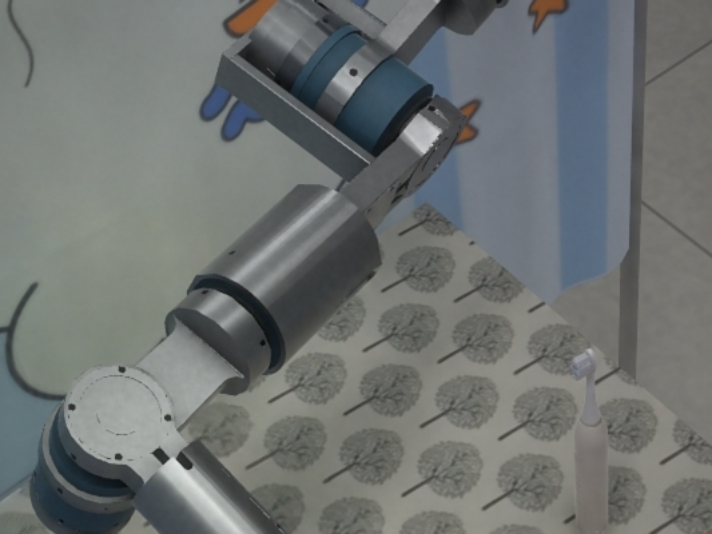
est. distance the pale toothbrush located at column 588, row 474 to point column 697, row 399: 41.9 inches.
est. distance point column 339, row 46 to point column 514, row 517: 16.4 inches.
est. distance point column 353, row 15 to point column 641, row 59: 26.4 inches.
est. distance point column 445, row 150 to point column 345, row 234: 5.4 inches.
